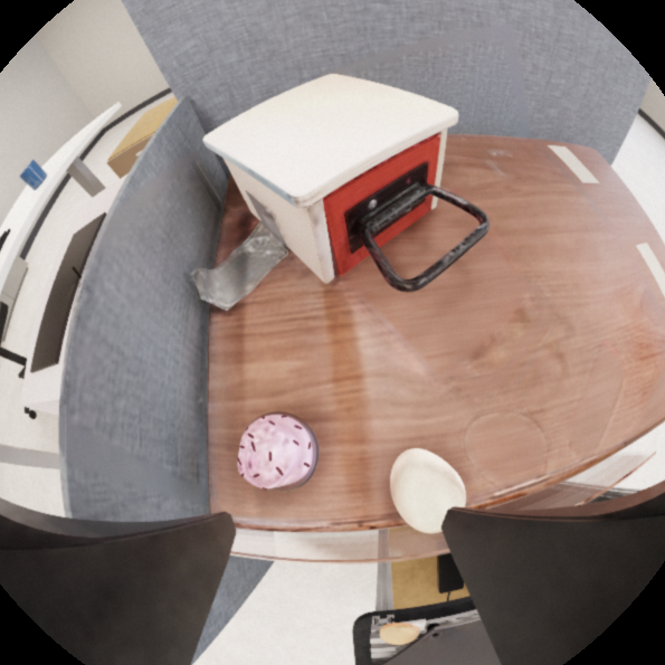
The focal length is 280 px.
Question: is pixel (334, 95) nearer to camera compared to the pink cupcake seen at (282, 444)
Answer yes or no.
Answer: no

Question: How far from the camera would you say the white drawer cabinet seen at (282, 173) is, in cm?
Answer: The white drawer cabinet seen at (282, 173) sits about 13.9cm away.

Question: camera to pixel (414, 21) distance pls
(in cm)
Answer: Its depth is about 15.3cm.

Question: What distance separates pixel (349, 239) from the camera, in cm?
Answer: I'd estimate 19.2cm.

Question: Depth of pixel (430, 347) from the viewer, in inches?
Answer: 7.6in or so.

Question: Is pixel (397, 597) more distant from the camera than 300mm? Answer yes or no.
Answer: yes

